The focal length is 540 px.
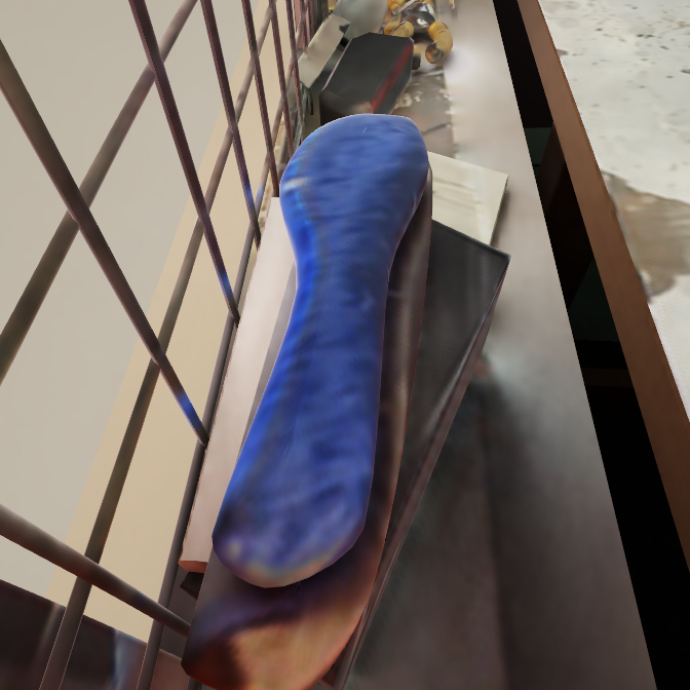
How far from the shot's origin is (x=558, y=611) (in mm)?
227

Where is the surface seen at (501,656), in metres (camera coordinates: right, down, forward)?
(0.055, 0.111, 0.219)

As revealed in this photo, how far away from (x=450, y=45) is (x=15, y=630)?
0.467m

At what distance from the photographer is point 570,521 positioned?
0.245 metres

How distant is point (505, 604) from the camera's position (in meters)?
0.228

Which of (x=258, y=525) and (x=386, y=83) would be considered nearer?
(x=258, y=525)

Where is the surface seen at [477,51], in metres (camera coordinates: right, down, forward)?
(0.112, -0.250, 0.452)

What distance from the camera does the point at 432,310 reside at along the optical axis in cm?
21.5

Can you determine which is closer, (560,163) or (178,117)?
(178,117)

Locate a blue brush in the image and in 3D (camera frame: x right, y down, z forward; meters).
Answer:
[358, 293], at (0.003, -0.016, 0.157)

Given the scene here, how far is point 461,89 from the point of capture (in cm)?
42.2

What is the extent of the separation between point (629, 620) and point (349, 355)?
16.3 centimetres

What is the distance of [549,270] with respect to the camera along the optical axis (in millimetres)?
318

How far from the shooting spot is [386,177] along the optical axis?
0.190m

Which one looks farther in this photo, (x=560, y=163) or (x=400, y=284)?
(x=560, y=163)

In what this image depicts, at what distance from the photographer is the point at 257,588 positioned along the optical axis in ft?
0.433

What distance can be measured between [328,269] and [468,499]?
13.6 cm

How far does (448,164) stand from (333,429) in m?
0.273
